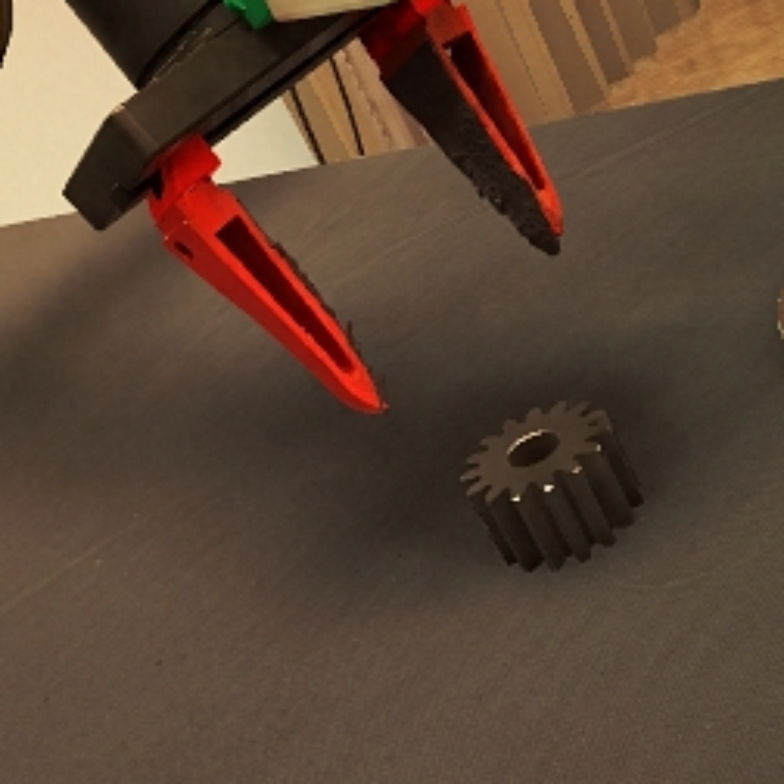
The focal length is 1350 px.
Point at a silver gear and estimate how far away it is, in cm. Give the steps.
Position in the image: (561, 477)
Opposite edges: (483, 522), (625, 451)
Apparent size = sqrt((625 - 483)^2 + (522 - 451)^2) = 159 px
Real size: about 4.1 cm
Depth = focal length * real size / apparent size = 1350 * 4.1 / 159 = 34.8 cm
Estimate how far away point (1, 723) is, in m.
0.427
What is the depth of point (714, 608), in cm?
31.2
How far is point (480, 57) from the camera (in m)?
0.348
